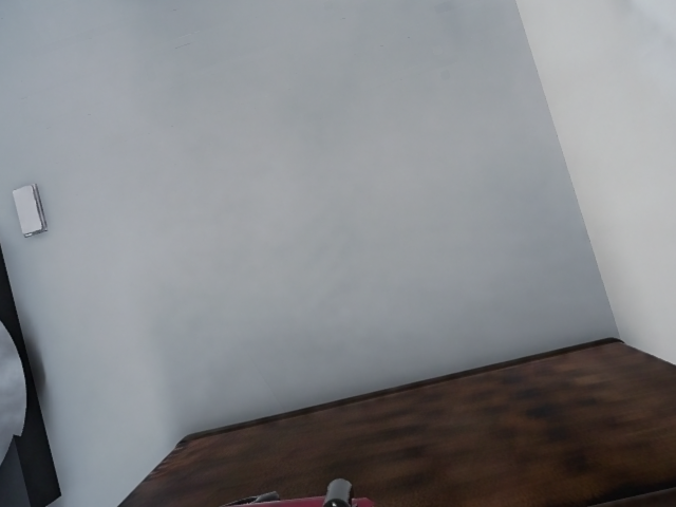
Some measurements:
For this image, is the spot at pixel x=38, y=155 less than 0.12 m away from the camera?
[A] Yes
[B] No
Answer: B
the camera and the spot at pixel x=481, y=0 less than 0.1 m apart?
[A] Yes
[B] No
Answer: B
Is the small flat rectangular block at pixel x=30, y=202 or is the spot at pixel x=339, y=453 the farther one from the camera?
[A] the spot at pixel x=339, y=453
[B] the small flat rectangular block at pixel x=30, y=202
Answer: B
